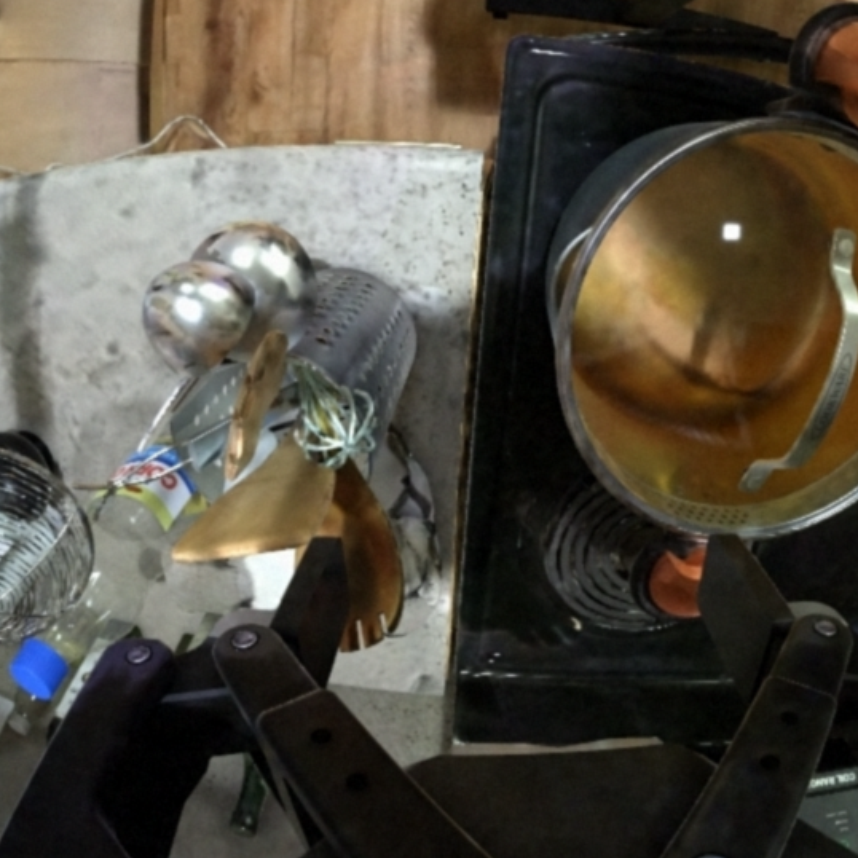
What is the Euclidean distance from the gripper fingertips to the glass pot lid seen at (732, 343)? (Unit: mm) 151
How far is the flat wooden spatula seen at (275, 496) laterally from where the fingertips are? (Unit: mm) Positive means right. -101
In camera terms, does the TCP go up or down to point at the pot seen at (838, 53)? up
Looking through the gripper camera, what's the vertical distance between the gripper's aim line and the wire strainer seen at (8, 638)? (Unit: mm) Count up as positive. -117
Distance from the end of the fingers to the point at (648, 555), please. (Unit: mm) 187
How far must you still advance to be level with the pot seen at (838, 53)? (Unit: mm) 88
